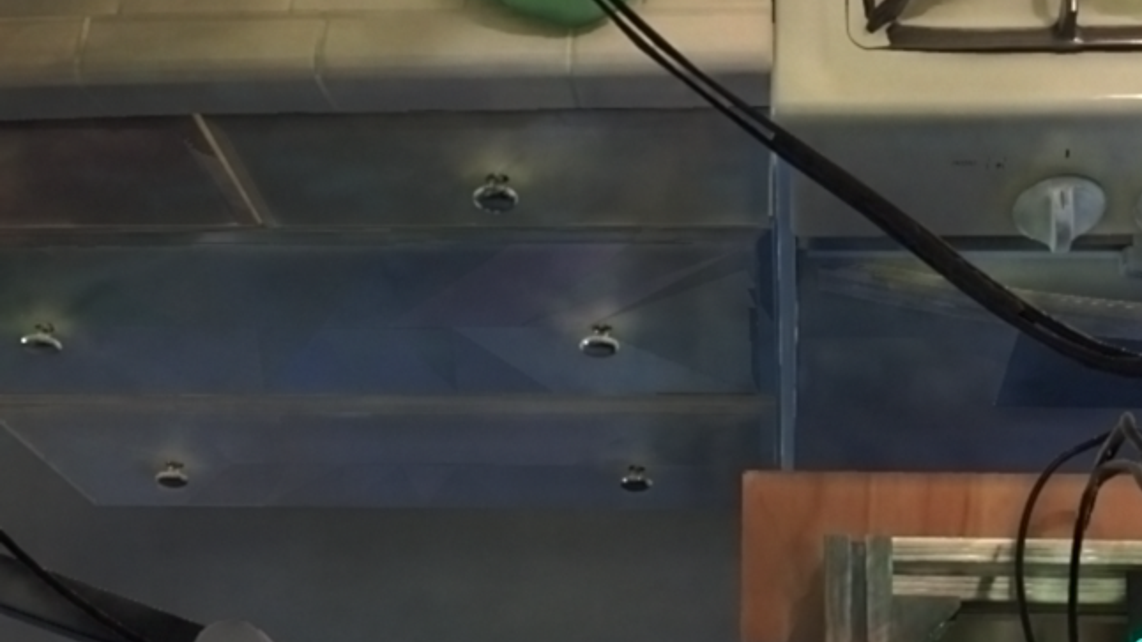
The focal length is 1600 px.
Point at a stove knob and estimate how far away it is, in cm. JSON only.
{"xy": [1050, 198], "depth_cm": 98.7}
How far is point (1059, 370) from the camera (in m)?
1.227
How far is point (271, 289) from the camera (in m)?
1.271
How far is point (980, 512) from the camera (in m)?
0.946
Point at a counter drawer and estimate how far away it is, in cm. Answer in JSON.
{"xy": [135, 322], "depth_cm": 133.6}
